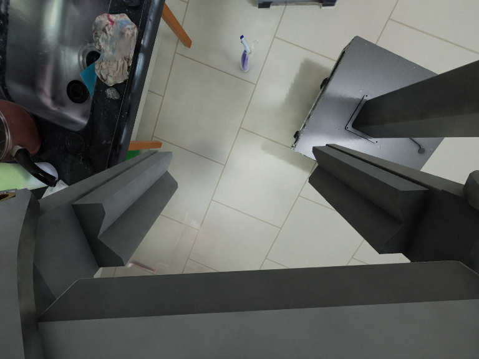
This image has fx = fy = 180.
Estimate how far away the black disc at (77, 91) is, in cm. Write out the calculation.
Actual span ≈ 8.1 cm
Opposite edges: (66, 91), (87, 91)
Span in the image = 87 − 66 = 21 px
Depth = focal length × actual span ÷ span in the image = 180 × 8.1 ÷ 21 = 69.4 cm
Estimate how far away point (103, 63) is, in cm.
49.5
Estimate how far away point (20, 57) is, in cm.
56.4
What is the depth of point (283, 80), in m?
1.254
